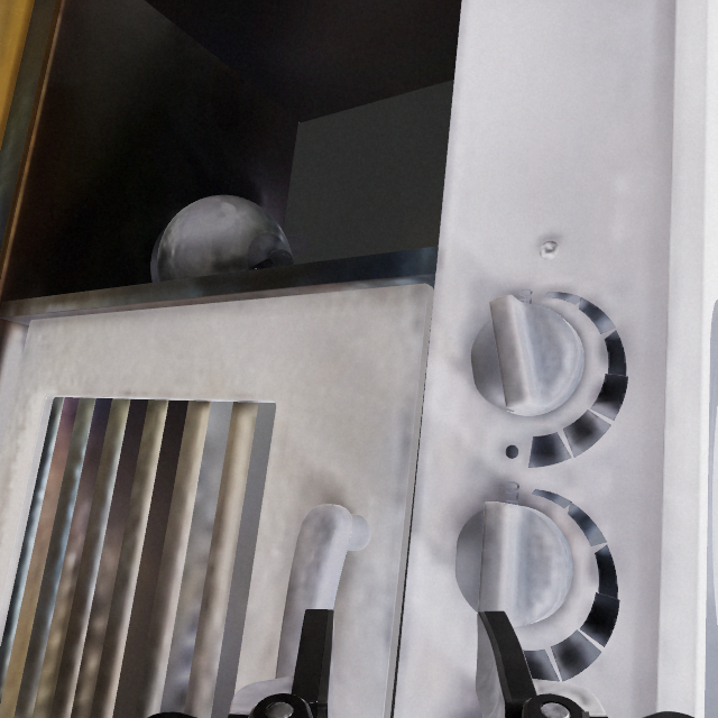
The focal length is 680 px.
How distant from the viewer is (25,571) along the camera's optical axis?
1.335ft

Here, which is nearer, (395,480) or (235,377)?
(395,480)

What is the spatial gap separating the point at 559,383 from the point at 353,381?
97 millimetres

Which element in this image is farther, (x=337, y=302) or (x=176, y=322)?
(x=176, y=322)

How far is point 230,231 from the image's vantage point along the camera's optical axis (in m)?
0.543

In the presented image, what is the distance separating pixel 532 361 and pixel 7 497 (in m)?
0.352

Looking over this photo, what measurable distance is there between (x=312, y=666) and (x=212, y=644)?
19.4 centimetres

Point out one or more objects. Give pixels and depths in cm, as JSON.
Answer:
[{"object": "hob knob", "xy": [507, 350], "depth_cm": 22.5}]

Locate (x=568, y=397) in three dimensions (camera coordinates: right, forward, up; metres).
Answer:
(0.071, 0.231, -0.013)

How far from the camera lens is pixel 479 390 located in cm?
24.1

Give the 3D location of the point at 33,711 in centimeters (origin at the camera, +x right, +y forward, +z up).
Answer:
(-17.9, 37.3, -19.3)

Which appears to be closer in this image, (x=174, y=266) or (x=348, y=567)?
(x=348, y=567)

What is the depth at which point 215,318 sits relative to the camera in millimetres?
355

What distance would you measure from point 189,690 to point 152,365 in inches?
6.53

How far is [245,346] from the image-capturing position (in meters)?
0.337

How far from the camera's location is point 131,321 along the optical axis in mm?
396

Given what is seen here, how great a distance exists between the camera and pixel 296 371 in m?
0.314

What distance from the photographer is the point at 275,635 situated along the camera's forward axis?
0.939ft
